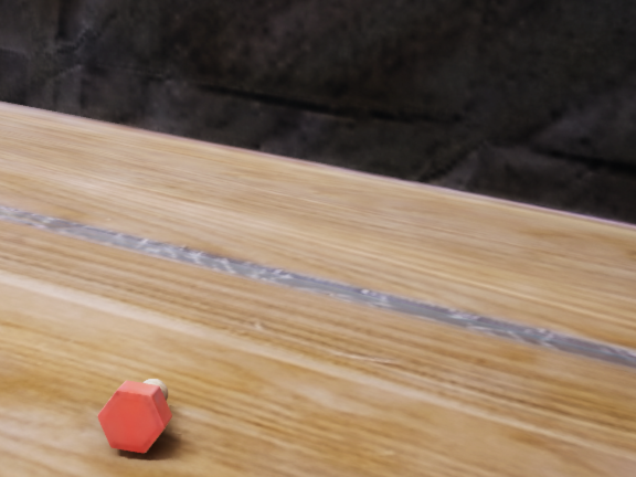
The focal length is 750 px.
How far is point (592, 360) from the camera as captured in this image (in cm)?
38.7

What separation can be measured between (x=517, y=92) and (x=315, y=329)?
1.168 feet

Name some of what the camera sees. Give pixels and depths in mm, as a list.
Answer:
- red screw [137, 427]: 265 mm

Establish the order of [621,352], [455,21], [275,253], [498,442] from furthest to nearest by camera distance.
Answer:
[455,21], [275,253], [621,352], [498,442]

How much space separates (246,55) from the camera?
68.9cm

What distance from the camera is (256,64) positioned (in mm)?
689

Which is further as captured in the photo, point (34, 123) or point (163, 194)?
point (34, 123)

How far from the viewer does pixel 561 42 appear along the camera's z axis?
62.2 centimetres

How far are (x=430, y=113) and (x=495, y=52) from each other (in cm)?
7.3

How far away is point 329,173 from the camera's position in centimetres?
65.6

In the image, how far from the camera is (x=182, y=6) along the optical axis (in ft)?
2.27

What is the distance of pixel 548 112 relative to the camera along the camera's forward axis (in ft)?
2.11

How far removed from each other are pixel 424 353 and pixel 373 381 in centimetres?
4.2

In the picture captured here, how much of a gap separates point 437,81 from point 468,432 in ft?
1.33

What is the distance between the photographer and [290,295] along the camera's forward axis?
41.3 centimetres

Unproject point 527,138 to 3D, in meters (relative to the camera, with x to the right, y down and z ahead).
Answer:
(0.179, -0.086, 0.653)

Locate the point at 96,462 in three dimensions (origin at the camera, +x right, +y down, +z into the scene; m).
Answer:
(-0.079, 0.079, 0.263)
